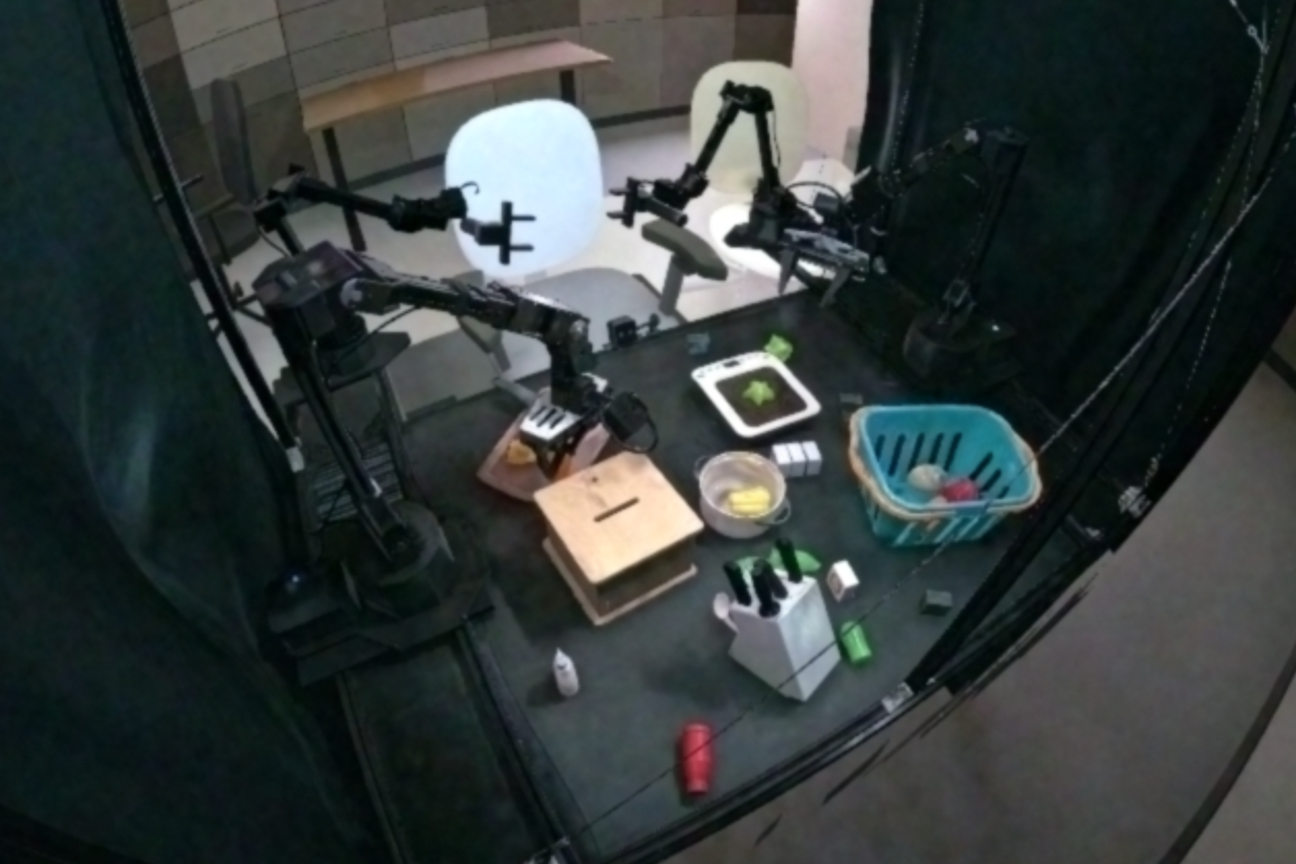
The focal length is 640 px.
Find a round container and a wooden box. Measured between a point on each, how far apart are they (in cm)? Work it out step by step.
Round container: pixel (750, 477), depth ≈ 91.2 cm
Wooden box: pixel (616, 500), depth ≈ 76.1 cm
Offset in the image plane ≈ 18.5 cm
Depth offset = 91.2 − 76.1 = 15.1 cm
Distance = √(offset in the image plane² + depth offset²) = √(18.5² + 15.1²) = 23.9 cm
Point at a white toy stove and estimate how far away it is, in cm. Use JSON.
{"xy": [725, 390], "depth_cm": 99.5}
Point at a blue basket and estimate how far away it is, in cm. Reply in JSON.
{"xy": [975, 421], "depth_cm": 85.8}
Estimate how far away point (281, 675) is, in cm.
73.2
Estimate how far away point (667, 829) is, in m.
0.61
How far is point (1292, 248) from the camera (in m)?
0.47
